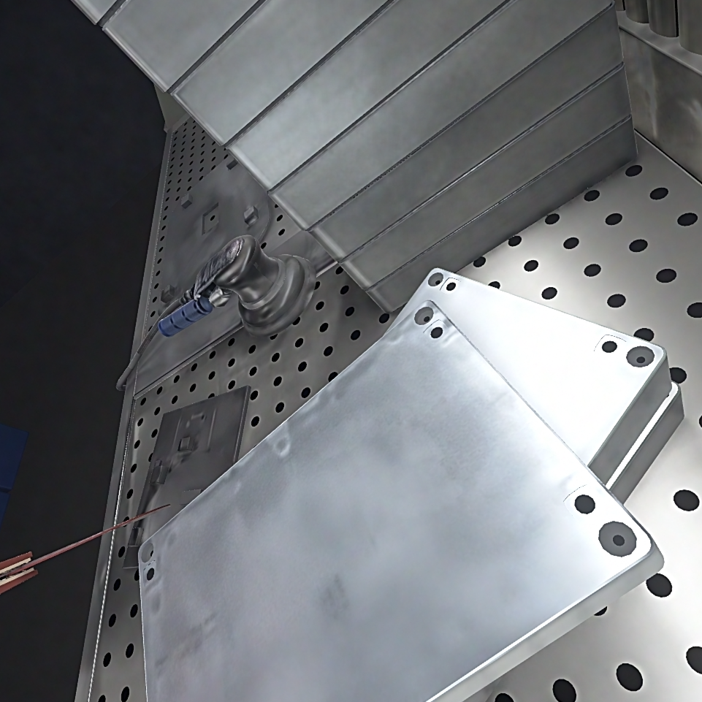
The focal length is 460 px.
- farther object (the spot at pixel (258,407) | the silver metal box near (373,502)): spot at pixel (258,407)
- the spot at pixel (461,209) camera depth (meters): 0.379
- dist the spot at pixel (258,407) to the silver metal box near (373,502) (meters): 0.305
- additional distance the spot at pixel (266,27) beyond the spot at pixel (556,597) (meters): 0.103
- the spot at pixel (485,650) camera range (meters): 0.165
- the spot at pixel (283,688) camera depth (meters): 0.201
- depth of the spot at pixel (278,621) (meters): 0.218
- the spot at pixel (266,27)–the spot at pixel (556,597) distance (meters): 0.315
